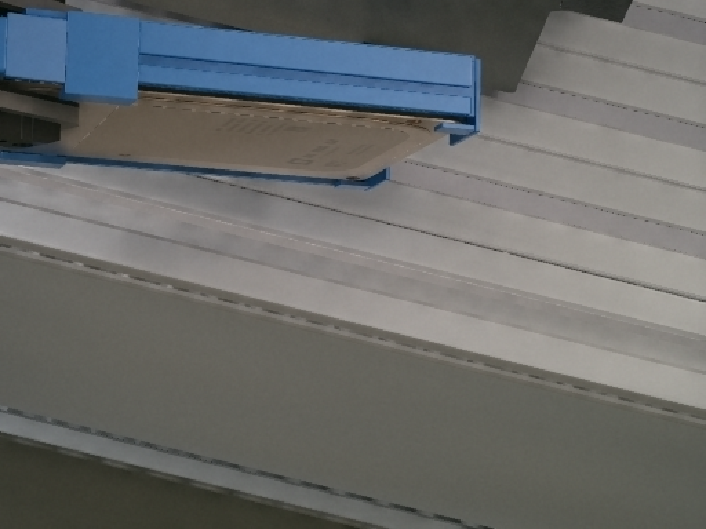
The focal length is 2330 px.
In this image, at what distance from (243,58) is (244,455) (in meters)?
0.77

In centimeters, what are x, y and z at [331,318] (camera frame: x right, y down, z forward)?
(-0.8, 2.0, 84.3)

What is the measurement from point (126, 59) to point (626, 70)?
9.64 inches

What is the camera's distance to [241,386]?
1169 mm

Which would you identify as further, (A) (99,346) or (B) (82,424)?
(B) (82,424)

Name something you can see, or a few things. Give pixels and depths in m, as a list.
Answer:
- drive caddy [157, 91]: 0.694 m

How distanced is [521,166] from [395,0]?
0.10 m

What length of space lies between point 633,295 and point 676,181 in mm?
46

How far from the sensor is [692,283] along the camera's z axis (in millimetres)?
849

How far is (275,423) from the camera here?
1.27 m

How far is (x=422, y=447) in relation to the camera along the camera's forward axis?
4.008 ft

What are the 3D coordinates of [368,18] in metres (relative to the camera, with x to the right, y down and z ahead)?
(0.006, -0.086, 0.812)

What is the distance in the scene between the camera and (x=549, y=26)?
86.7 centimetres

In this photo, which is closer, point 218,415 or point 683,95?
point 683,95

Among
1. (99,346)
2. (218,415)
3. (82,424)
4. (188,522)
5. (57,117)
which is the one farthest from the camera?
(188,522)

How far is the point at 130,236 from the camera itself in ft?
2.77

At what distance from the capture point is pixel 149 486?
164.6 centimetres

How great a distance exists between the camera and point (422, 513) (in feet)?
4.96
